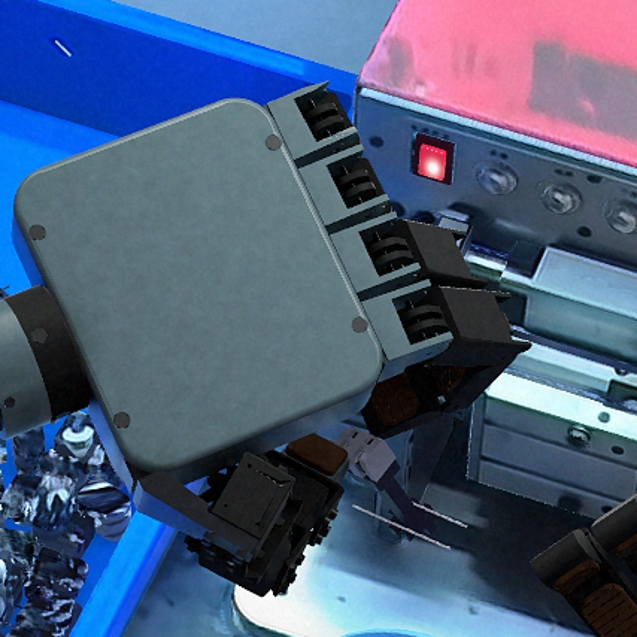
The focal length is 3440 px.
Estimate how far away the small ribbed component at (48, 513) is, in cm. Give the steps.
Actual size ≈ 2.9 cm
Endpoints: (37, 536), (66, 477)
Apparent size = √((66 − 37)² + (536 − 477)²) = 66 px
Distance = focal length × actual size ÷ apparent size = 3440 × 2.9 ÷ 66 = 151.2 cm
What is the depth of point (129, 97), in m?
1.64
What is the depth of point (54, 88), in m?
1.65
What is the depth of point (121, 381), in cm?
107.6
